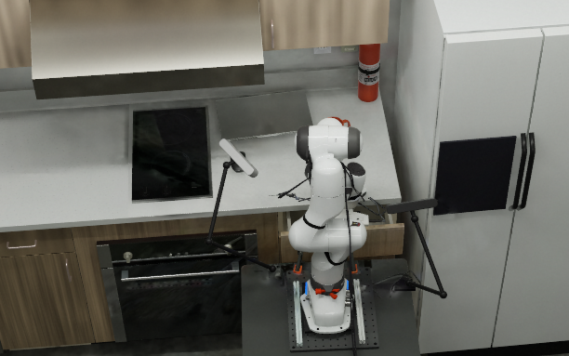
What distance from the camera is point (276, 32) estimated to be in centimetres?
426.2

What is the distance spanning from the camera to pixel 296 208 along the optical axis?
4.50 metres

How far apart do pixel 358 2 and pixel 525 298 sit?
4.530ft

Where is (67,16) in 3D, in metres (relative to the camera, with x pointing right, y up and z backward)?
(-0.716, 0.534, -4.060)

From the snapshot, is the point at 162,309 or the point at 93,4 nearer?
the point at 93,4

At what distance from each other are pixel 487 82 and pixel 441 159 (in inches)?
13.73

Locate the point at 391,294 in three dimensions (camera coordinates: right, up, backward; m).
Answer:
(0.381, -0.413, -4.356)

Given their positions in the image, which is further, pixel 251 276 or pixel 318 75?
pixel 318 75

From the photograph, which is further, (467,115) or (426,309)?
(426,309)

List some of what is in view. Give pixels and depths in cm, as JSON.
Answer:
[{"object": "red canister", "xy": [368, 73], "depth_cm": 475.2}, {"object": "grey rectangular slab", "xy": [253, 114], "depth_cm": 479.6}]

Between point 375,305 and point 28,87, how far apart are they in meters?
1.62

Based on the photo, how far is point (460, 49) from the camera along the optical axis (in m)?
3.83

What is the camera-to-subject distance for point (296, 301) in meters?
4.30

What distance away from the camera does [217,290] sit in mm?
4794

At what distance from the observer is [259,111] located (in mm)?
4809

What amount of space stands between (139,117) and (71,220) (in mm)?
572

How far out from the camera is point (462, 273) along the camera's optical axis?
4600 mm

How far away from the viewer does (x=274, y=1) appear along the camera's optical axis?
4166mm
